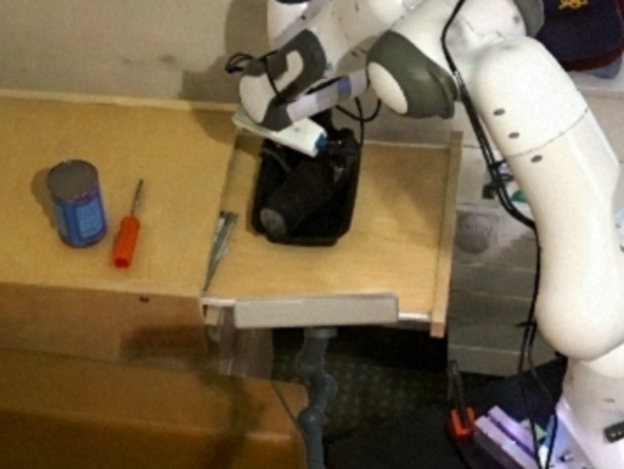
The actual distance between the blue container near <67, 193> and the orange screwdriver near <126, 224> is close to eleven centimetres.
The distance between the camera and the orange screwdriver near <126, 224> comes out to two hundred sixty centimetres.
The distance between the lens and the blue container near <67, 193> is two hundred fifty-three centimetres.
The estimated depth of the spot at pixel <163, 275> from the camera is two hundred fifty-seven centimetres.
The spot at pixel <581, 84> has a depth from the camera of two hundred seventy-three centimetres.
